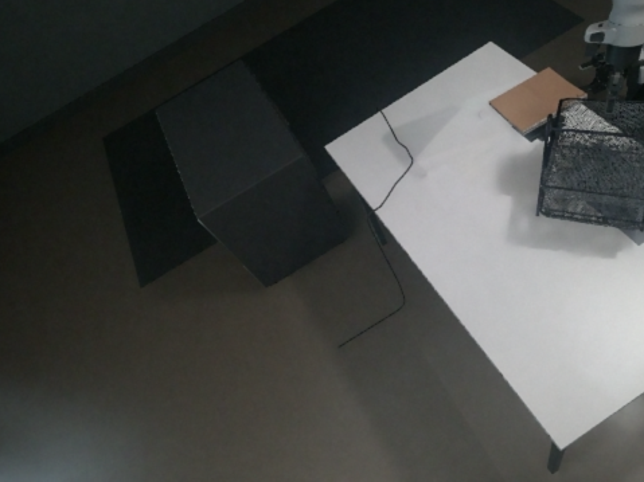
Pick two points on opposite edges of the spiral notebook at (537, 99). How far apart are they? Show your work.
Real size ≈ 25.6 cm
Edge pixels: (504, 119), (568, 82)
Apparent size = √((568 − 504)² + (119 − 82)²) = 74 px
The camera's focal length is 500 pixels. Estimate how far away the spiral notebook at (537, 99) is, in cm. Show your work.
Depth = focal length × real size ÷ apparent size = 500 × 25.6 ÷ 74 = 173.0 cm
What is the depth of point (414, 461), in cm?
193.2
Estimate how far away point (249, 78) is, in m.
2.376
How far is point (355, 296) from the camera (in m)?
2.384
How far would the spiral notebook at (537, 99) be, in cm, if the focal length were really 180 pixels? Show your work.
Depth = focal length × real size ÷ apparent size = 180 × 25.6 ÷ 74 = 62.3 cm
